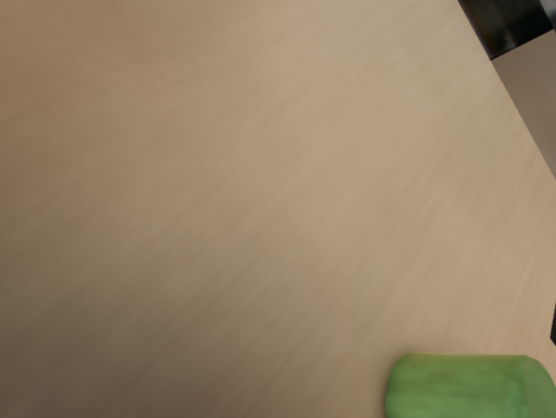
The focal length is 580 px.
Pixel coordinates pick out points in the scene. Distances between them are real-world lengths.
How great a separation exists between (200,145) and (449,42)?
363mm

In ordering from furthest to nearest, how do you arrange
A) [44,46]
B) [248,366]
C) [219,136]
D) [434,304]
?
[434,304], [219,136], [248,366], [44,46]

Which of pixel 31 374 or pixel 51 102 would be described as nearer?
pixel 31 374

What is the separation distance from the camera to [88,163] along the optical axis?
0.894 ft

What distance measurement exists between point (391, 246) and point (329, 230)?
6.5 cm

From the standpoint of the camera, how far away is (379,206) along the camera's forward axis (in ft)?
1.382

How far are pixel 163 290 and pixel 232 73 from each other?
14.7cm

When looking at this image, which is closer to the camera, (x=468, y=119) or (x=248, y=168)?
(x=248, y=168)

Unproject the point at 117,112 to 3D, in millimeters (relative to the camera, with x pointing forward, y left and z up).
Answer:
(292, 80, 48)

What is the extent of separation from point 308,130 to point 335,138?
0.086ft

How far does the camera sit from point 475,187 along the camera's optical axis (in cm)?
53.3

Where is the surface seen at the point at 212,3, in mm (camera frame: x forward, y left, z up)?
(363, 41, 127)

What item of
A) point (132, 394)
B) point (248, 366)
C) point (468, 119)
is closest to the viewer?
point (132, 394)

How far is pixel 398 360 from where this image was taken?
0.382 m

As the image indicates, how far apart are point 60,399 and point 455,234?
1.147 ft

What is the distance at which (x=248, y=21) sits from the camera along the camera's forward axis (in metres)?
0.381

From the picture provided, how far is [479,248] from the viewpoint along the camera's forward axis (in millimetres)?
505

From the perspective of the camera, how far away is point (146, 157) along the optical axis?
11.63 inches

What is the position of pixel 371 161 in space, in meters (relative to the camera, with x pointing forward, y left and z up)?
(0.431, -0.070, 0.035)

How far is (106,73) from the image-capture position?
0.294 metres

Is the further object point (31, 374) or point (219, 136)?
point (219, 136)

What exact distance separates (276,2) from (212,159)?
0.482 feet

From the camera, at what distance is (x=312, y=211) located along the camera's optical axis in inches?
14.55
